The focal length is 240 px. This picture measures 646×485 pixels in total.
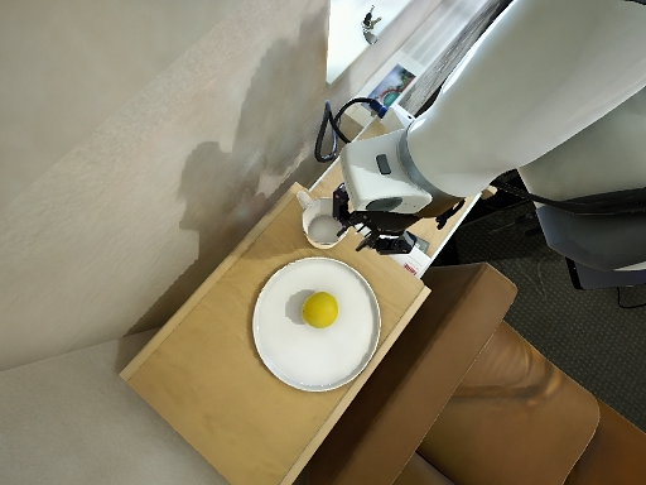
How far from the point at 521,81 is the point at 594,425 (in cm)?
117.9

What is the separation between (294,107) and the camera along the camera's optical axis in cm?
54.5

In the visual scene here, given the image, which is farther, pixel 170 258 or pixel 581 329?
pixel 581 329

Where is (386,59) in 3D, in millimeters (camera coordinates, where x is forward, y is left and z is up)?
(787, -208, 596)

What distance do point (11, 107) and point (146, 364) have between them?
1.565 ft

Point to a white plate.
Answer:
(290, 347)

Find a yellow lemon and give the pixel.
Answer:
(323,315)

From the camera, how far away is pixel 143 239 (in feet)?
1.43

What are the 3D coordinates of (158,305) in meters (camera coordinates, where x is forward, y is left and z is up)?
(0.655, 0.448, -0.170)

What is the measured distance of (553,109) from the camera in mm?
130

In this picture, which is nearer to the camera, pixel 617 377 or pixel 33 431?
pixel 33 431

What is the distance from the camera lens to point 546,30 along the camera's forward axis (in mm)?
116

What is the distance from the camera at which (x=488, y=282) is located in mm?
586

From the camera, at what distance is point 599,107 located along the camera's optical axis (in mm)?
128

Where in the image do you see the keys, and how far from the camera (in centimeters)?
(369,23), 60.3 centimeters

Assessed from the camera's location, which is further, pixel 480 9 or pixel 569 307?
pixel 569 307

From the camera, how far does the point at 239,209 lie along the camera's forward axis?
2.157 feet

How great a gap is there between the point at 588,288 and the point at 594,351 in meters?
1.19

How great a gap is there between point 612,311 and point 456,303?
4.812 ft

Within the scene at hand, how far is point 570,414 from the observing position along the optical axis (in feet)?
2.47
